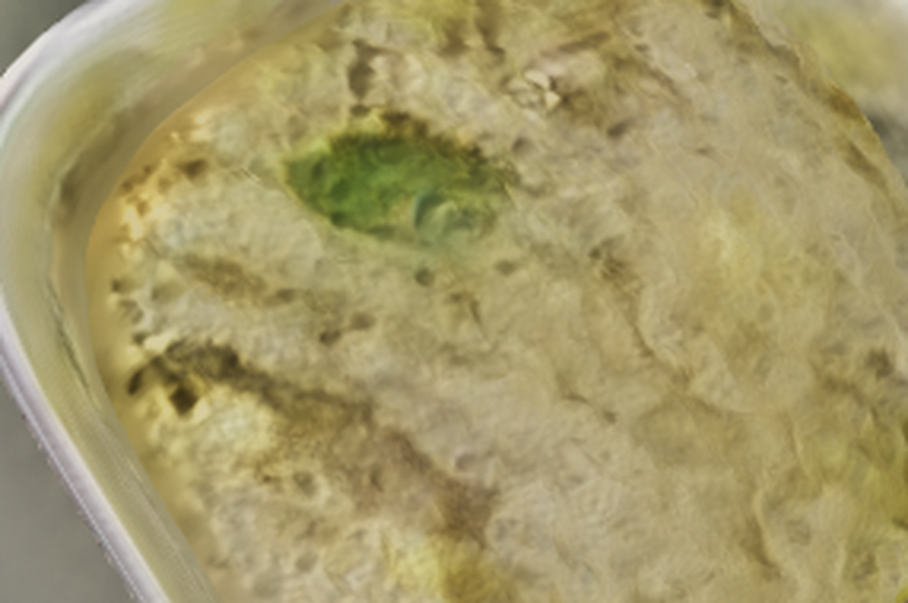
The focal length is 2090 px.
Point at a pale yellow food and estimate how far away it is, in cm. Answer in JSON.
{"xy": [407, 299], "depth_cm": 28.6}
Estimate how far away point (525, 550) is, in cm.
28.4
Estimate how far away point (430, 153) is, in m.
0.293
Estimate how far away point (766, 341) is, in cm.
29.0
